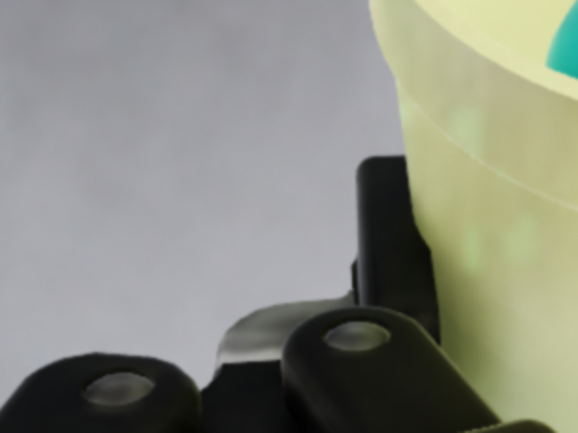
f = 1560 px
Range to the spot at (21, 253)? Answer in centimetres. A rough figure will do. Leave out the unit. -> 28
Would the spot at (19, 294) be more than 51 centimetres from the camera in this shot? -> no
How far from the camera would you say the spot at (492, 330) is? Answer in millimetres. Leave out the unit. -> 136
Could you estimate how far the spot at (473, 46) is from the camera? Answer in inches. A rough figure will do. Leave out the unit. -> 4
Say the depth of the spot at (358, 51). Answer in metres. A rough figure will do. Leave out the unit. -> 0.25
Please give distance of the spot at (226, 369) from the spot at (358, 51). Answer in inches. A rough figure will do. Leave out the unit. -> 5
